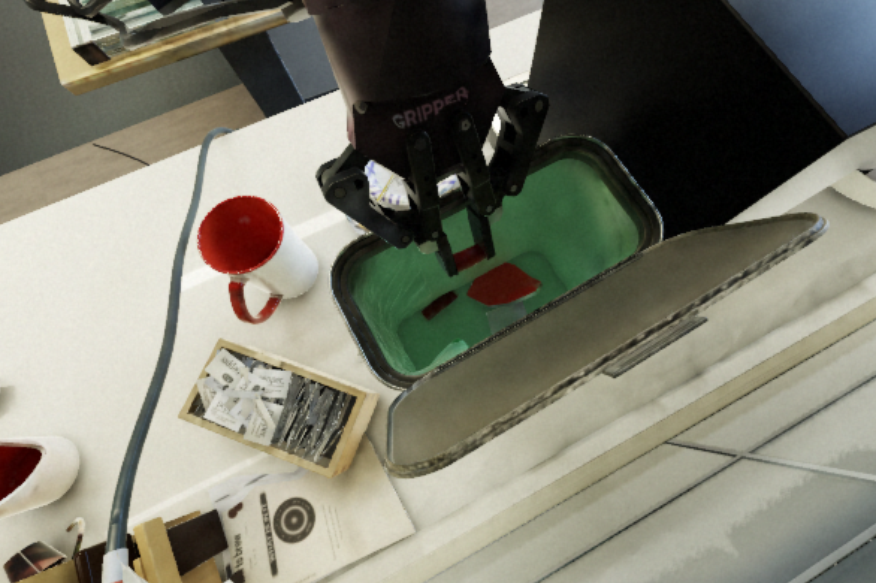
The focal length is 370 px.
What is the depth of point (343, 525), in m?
0.41
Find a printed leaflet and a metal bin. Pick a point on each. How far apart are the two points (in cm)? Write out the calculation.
Printed leaflet: at (331, 517), depth ~ 40.9 cm
Metal bin: at (482, 393), depth ~ 17.6 cm
Offset in the image plane ~ 24.9 cm
Depth offset = 40.9 - 17.6 = 23.3 cm
Distance = sqrt(offset in the image plane**2 + depth offset**2) = sqrt(24.9**2 + 23.3**2) = 34.1 cm
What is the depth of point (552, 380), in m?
0.15
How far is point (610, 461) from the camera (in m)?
0.34
